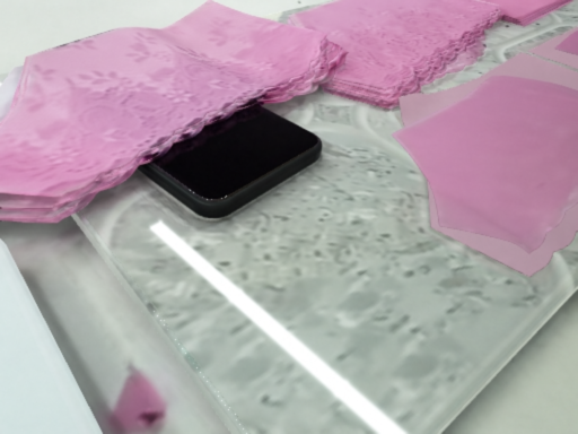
Input: Which object lies further away from the lens, pixel (368, 37) or the black phone @ (262, 148)?
Output: pixel (368, 37)
Input: From where the camera is, is pixel (546, 274) the more distant one compared to pixel (236, 137)?
Output: no
Input: How far into the scene is pixel (157, 317), counting from the camera?
Output: 16.0cm
Input: How much distance separates the camera from pixel (577, 242)?
Output: 20.1cm
